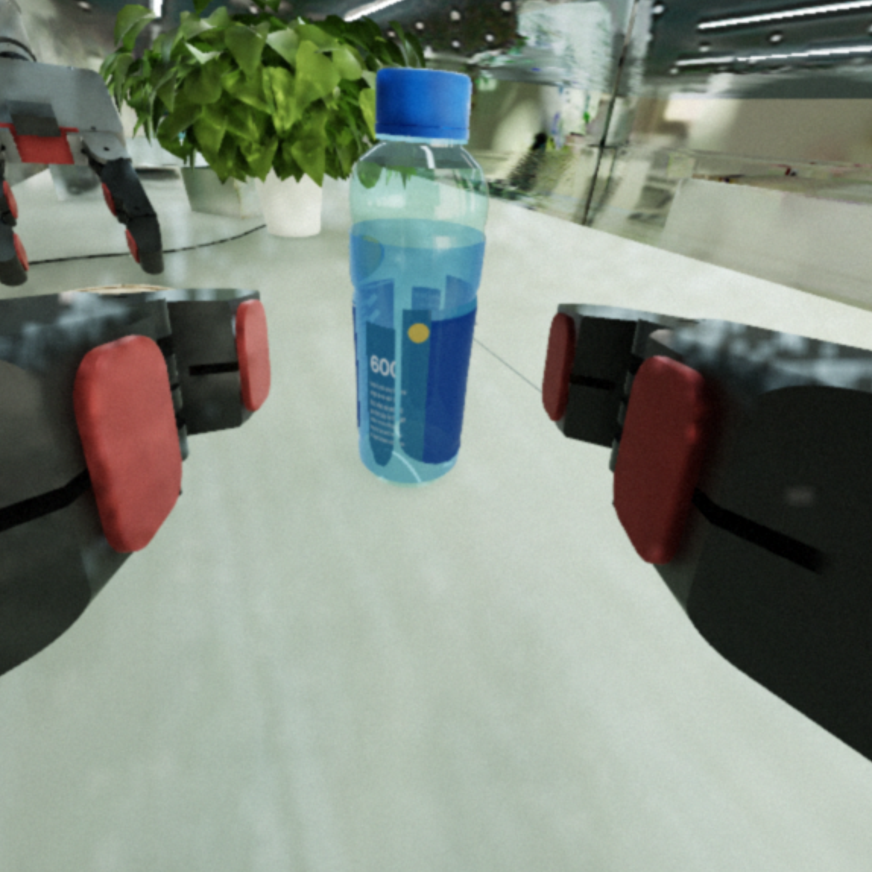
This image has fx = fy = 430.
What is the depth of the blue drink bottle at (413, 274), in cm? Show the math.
Real size ≈ 17.8 cm
Edge pixels: (398, 487), (423, 138)
Size in pixels = sqrt((423 - 398)^2 + (487 - 138)^2) = 350 px
Depth = focal length * real size / size in pixels = 430 * 17.8 / 350 = 21.9 cm
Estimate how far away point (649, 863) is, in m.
0.137
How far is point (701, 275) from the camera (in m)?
0.737
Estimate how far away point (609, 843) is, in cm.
14.1
